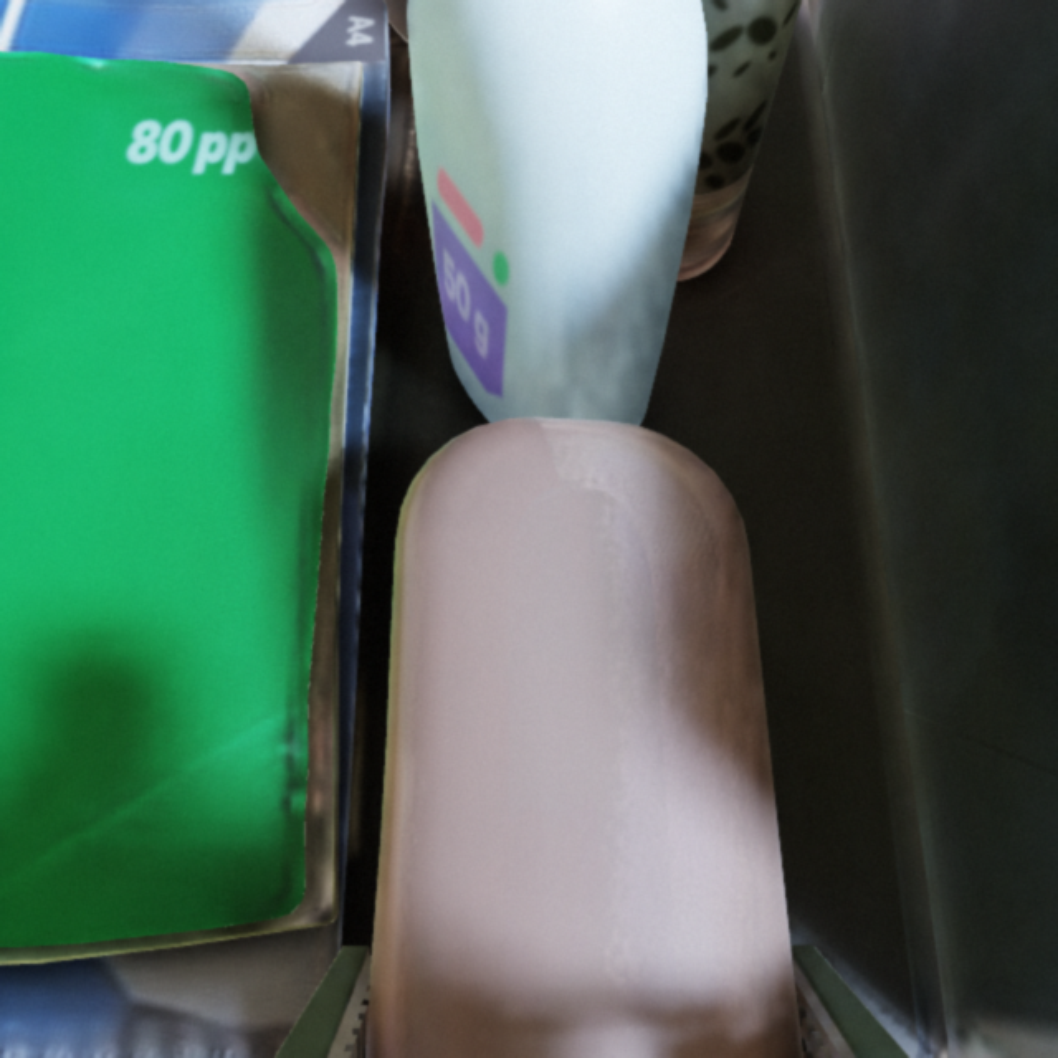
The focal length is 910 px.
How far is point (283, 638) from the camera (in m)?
0.208
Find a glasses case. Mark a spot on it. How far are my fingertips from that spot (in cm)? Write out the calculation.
Where the fingertips would meet: at (576, 999), depth: about 16.3 cm
Glasses case: at (600, 916), depth: about 13.4 cm
Forward = object depth - fingertip depth = 13.4 - 16.3 = -2.9 cm
Right of the fingertips: about 0.2 cm
Down from the fingertips: about -2.7 cm
Total distance = sqrt(forward^2 + right^2 + down^2) = sqrt((-2.9)^2 + 0.2^2 + (-2.7)^2) = 4.0 cm
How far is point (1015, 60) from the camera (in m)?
0.212
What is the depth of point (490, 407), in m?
0.269
